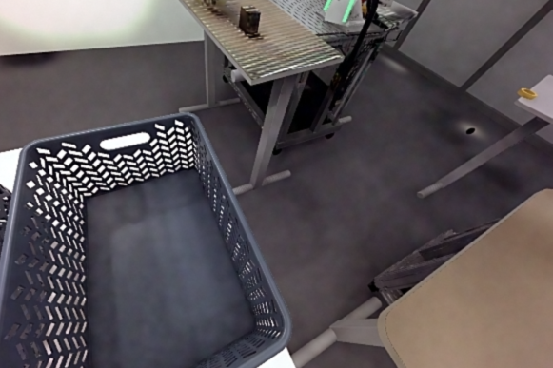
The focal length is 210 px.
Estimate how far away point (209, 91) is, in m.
1.690
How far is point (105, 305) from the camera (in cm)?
26.6
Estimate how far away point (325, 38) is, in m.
0.947
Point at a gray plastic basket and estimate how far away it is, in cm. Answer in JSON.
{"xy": [190, 290], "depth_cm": 28.7}
